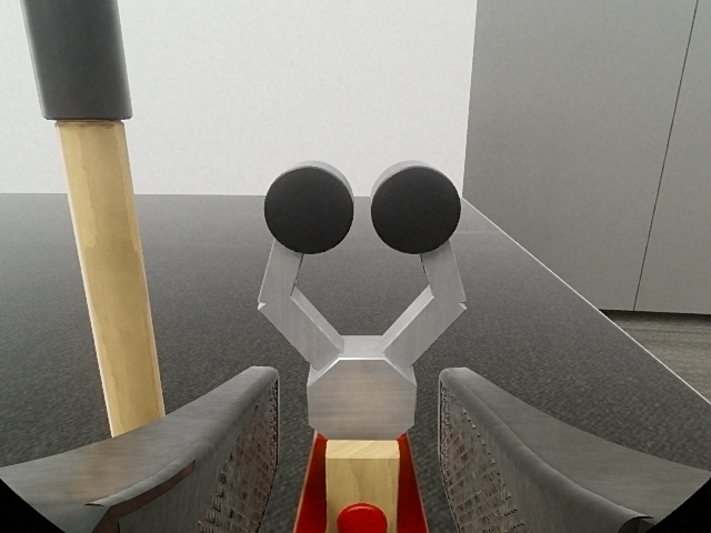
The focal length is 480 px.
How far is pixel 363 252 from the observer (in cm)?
52.0

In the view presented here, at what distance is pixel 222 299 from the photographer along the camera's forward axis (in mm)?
394

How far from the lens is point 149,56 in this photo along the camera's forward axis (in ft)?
2.559

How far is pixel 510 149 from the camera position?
6.305 feet

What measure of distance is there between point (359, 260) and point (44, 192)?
26.45 inches

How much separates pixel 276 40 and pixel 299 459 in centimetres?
71.7

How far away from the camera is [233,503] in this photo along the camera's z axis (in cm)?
7.1

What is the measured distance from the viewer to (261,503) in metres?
0.090

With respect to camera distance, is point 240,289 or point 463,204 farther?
point 463,204

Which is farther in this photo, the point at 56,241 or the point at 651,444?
the point at 56,241

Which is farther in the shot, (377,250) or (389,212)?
(377,250)

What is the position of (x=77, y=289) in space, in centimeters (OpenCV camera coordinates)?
(-23.8, 1.9, 41.3)

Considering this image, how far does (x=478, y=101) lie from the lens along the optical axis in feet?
6.163

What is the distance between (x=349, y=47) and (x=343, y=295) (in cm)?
52.4

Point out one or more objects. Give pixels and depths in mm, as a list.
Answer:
- nippers [299,209]: 85 mm
- stick [106,208]: 85 mm

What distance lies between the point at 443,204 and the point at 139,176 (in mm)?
865

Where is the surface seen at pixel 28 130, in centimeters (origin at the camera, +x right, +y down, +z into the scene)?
(-55.6, -23.1, 82.1)

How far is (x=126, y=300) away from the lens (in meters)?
0.091
